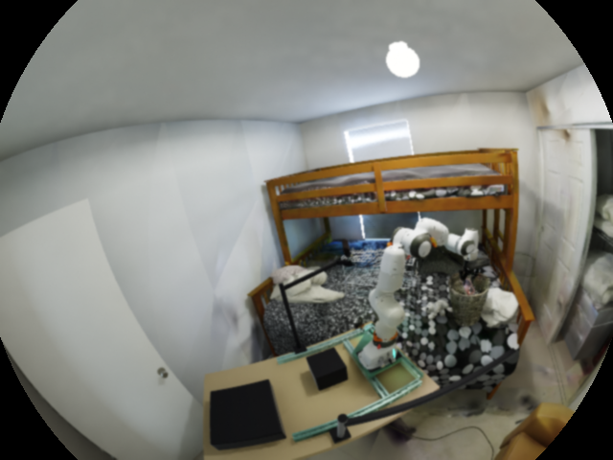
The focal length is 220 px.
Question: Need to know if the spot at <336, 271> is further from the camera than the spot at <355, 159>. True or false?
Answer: false

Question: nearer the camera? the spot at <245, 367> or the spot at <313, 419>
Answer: The spot at <313, 419>, by the look of it.

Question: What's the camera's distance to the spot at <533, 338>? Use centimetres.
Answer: 123 cm.

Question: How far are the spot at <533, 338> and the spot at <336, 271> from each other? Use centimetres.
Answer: About 237 cm, straight-line.

